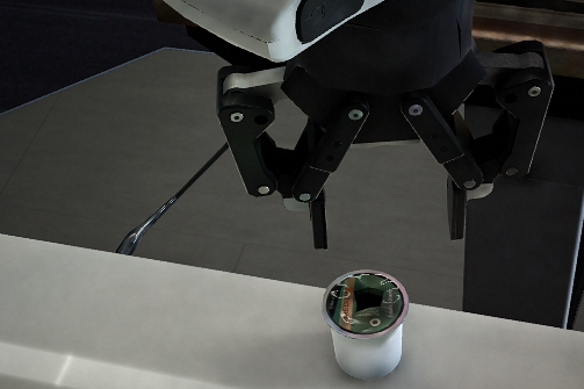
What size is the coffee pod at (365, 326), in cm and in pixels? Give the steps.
Real span ~ 6.1 cm
Edges: (365, 269), (365, 379)
Span in pixels = 379 - 269 = 110 px
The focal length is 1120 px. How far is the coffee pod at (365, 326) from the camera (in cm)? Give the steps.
Distance = focal length * real span / span in pixels = 1120 * 6.1 / 110 = 62.1 cm
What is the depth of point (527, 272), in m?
1.033
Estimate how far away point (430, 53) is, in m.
0.420
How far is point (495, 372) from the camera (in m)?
0.612
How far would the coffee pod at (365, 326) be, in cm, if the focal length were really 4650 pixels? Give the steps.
Distance = focal length * real span / span in pixels = 4650 * 6.1 / 110 = 257.9 cm
